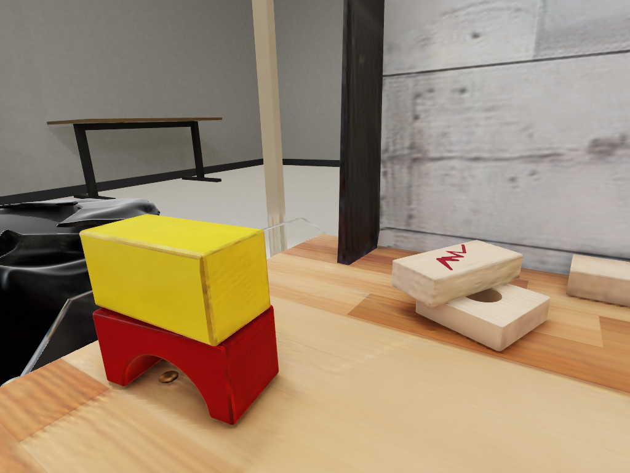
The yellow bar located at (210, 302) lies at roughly 10.5 cm from the camera.
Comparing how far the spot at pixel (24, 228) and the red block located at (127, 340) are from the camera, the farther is the spot at pixel (24, 228).
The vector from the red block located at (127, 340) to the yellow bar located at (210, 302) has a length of 4.6 cm.
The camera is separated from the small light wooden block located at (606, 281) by 18.7 cm.
